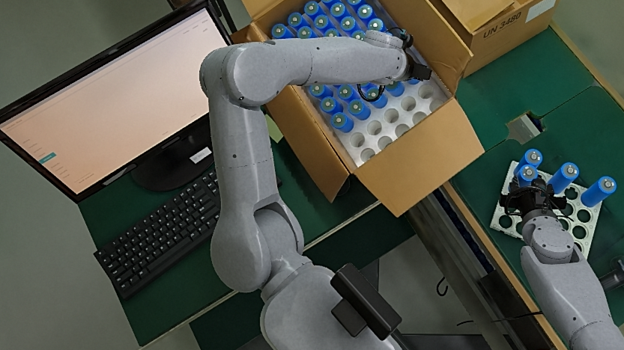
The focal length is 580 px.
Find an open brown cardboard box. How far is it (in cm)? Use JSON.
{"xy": [419, 156], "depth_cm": 125.5}
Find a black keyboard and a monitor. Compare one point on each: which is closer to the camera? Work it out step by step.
Black keyboard: pixel (177, 224), depth ≈ 143.4 cm
Monitor: pixel (96, 123), depth ≈ 128.2 cm
Comparison: 128.2 < 143.4
Closer: monitor
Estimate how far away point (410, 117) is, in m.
1.41
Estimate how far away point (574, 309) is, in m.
0.95
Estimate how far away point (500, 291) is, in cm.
165.8
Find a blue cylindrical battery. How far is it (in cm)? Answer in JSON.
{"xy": [596, 189], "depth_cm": 130.9}
